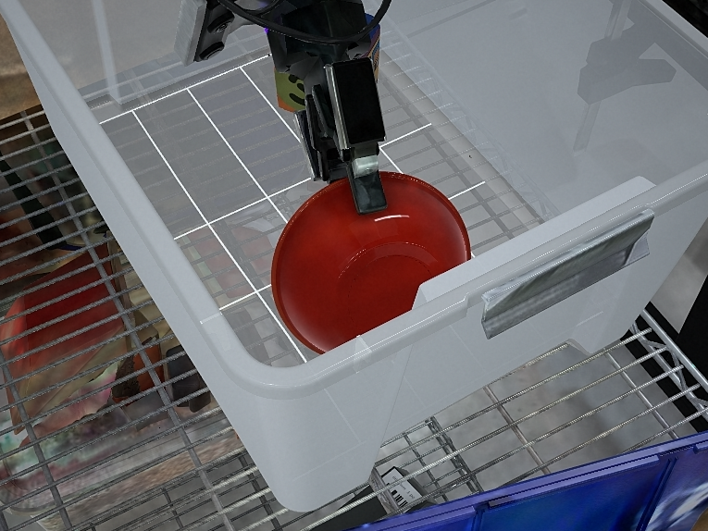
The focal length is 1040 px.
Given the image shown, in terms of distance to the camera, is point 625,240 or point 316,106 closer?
point 625,240

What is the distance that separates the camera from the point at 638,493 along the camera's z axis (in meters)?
0.678

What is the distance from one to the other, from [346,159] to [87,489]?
67.6cm

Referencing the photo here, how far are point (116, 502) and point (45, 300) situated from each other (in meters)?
0.308

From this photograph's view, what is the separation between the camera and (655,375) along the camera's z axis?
5.234 feet

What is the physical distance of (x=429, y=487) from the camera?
1.545m

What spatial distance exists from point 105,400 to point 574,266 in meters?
0.759

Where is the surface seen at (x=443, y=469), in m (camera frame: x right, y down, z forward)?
(0.135, 0.306, 1.563)

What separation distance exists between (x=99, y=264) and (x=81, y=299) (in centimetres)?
31.8

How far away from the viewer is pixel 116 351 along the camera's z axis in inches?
46.87

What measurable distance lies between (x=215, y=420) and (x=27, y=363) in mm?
238

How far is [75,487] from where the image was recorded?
1.218 metres

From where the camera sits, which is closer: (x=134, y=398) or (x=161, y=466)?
(x=134, y=398)

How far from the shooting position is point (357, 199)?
0.736 meters

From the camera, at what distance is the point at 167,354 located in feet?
4.171

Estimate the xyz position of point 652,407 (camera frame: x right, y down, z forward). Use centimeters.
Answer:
(23.3, 11.1, 81.7)

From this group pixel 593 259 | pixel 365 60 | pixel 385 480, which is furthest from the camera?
pixel 385 480

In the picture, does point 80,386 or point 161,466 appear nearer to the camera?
point 80,386

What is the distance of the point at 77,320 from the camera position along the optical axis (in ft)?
3.874

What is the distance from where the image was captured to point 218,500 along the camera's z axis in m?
0.766

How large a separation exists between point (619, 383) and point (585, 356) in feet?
0.224

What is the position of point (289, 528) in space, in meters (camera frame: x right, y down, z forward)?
(-0.094, 0.382, 1.501)

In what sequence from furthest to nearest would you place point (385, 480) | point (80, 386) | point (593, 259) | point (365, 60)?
point (385, 480) → point (80, 386) → point (365, 60) → point (593, 259)
